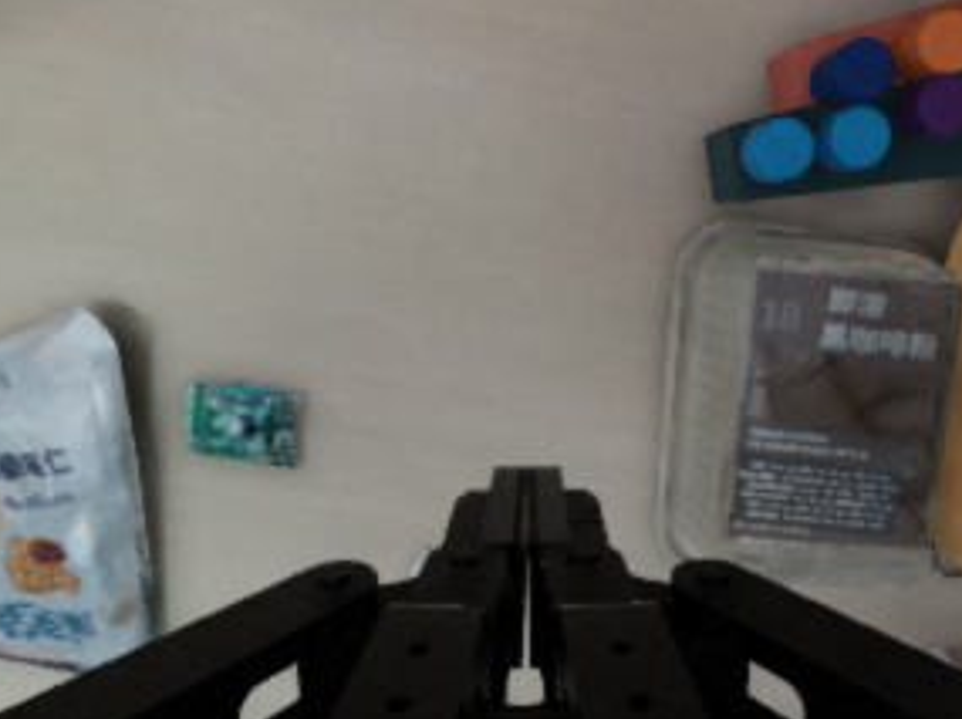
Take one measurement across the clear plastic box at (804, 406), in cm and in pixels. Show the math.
True size ≈ 12.4 cm
Edge pixels: (662, 389), (948, 425)
Size in pixels = √((948 − 662)² + (425 − 389)²) = 288 px
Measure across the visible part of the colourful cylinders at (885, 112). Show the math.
True size ≈ 6.8 cm
Edge pixels: (874, 22), (894, 183)
Size in pixels = √((894 − 874)² + (183 − 22)²) = 162 px
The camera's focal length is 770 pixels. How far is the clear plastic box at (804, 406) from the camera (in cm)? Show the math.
Distance from the camera = focal length × true size ÷ size in pixels = 770 × 12.4 ÷ 288 = 33.2 cm
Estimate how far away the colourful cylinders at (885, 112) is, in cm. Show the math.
Distance from the camera = focal length × true size ÷ size in pixels = 770 × 6.8 ÷ 162 = 32.3 cm
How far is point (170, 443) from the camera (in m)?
0.379
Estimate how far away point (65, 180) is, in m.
0.358
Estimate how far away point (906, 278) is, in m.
0.318
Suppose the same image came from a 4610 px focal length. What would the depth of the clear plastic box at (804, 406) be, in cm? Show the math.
Distance from the camera = focal length × true size ÷ size in pixels = 4610 × 12.4 ÷ 288 = 198.5 cm
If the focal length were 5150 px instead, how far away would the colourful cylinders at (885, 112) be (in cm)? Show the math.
Distance from the camera = focal length × true size ÷ size in pixels = 5150 × 6.8 ÷ 162 = 216.2 cm
